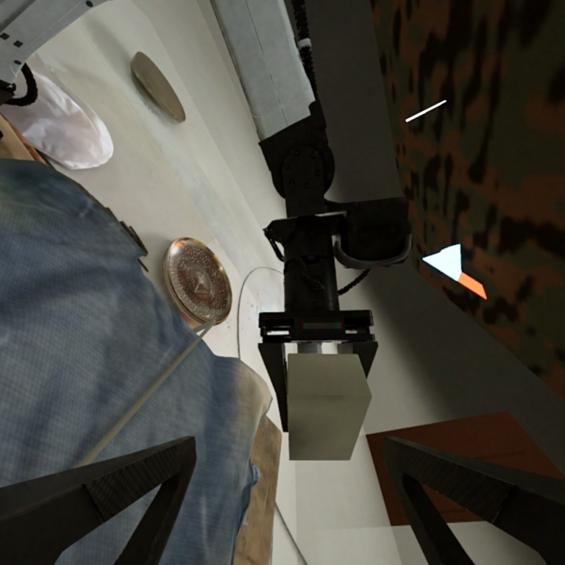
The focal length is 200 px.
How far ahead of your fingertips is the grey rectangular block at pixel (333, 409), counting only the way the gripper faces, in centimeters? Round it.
4 centimeters
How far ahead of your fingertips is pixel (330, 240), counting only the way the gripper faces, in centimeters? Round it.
11 centimeters
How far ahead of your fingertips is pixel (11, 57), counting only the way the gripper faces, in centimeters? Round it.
7 centimeters
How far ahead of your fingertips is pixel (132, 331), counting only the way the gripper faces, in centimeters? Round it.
11 centimeters
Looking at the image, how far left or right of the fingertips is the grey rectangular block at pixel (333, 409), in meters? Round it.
right: 0.03 meters
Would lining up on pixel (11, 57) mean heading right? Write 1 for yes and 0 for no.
0
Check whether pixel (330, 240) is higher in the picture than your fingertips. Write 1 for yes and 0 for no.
1
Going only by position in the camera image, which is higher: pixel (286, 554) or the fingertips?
the fingertips
